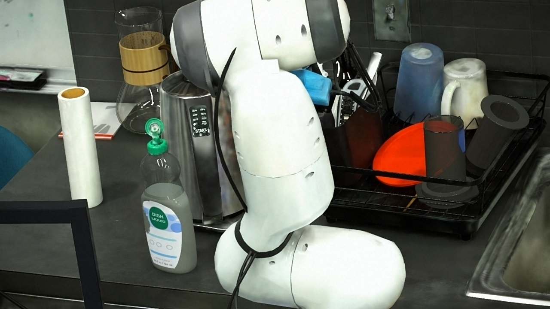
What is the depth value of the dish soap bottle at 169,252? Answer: 9.7ft from the camera.
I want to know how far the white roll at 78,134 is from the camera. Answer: I'd say 10.3ft.
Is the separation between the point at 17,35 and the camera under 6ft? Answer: No
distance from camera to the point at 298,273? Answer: Roughly 7.8ft.
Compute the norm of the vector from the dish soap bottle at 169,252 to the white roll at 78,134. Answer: 1.0ft or so.
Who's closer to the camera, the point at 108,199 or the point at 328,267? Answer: the point at 328,267
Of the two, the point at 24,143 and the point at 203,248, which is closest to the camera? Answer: Pretty sure it's the point at 203,248.
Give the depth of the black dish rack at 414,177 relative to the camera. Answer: It's 9.6ft away.
